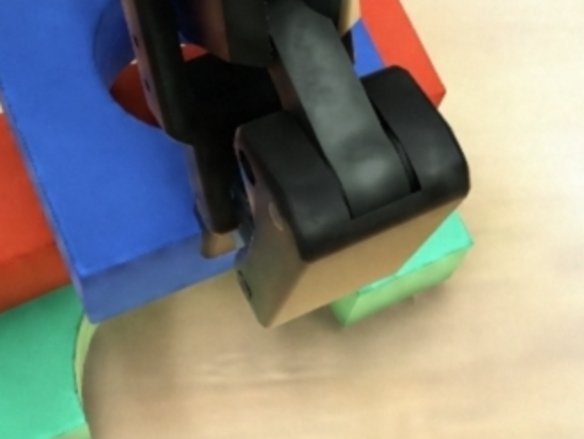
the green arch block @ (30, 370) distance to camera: 35.4 centimetres
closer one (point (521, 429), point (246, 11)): point (246, 11)
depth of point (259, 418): 39.2 centimetres
